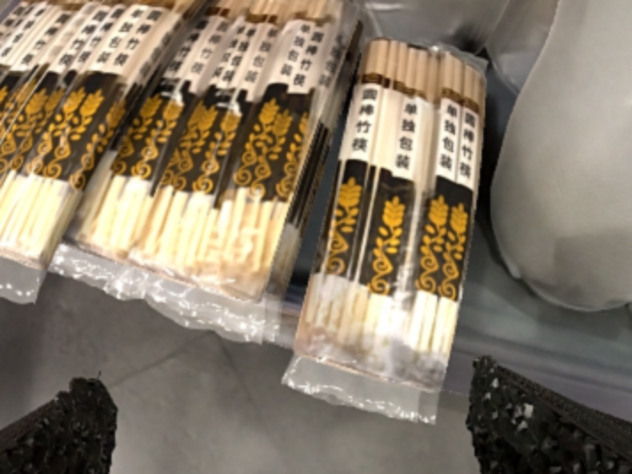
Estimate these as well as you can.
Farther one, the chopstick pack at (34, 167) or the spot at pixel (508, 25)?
the spot at pixel (508, 25)

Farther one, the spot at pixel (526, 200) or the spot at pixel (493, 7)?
the spot at pixel (493, 7)

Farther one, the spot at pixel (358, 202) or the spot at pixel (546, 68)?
the spot at pixel (358, 202)

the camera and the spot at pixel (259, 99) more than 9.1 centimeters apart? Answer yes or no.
yes

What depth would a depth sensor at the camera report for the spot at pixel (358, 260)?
approx. 21.3 centimeters

